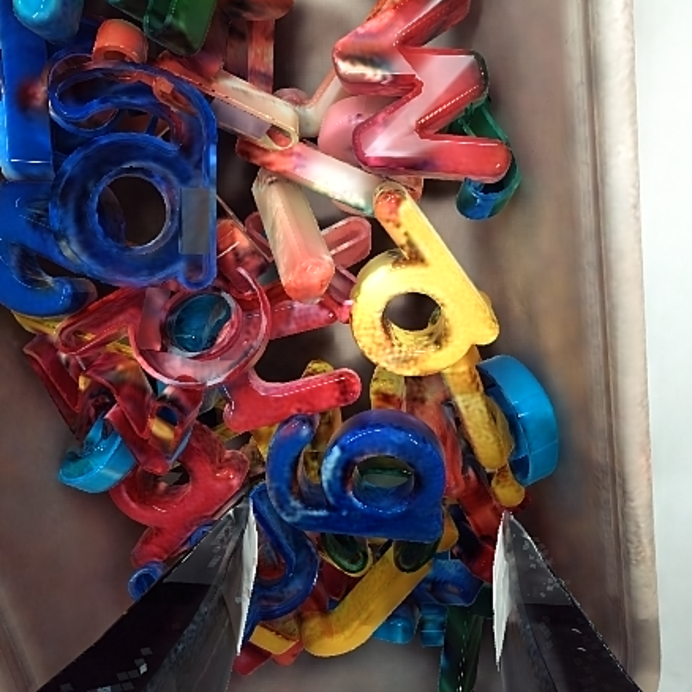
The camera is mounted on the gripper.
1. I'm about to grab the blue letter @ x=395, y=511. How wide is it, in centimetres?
Approximately 2.2 cm.
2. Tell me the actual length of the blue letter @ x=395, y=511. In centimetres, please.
Approximately 3.2 cm.
